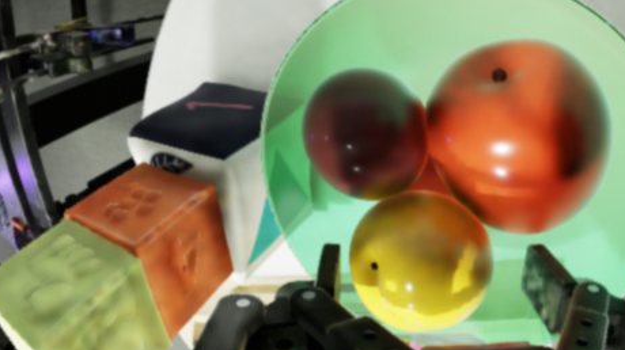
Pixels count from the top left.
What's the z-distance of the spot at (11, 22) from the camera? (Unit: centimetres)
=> 26 cm.
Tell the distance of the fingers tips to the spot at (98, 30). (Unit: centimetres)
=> 36 cm.
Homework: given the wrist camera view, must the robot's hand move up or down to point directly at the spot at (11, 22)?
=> Up.
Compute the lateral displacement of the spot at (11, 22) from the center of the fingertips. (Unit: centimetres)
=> Left by 36 cm.
